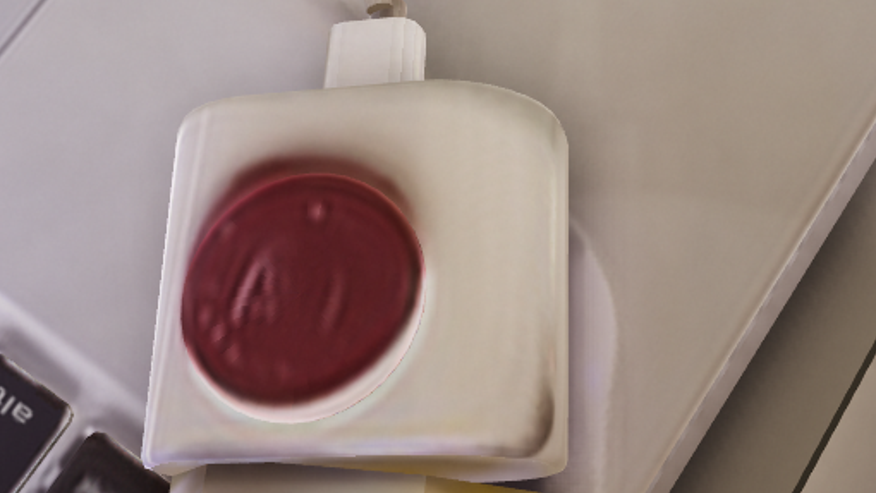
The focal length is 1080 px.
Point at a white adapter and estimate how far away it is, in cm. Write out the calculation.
Position in the image: (431, 311)
Edges: (161, 274), (568, 283)
Size in pixels = √((568 - 161)² + (283 - 274)²) = 407 px
Real size ≈ 4.0 cm
Distance from the camera = focal length × real size / size in pixels = 1080 × 4.0 / 407 = 10.6 cm
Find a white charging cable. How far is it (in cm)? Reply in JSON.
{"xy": [356, 57], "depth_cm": 11.7}
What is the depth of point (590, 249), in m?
0.127
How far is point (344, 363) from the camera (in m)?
0.098
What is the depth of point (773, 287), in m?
0.121
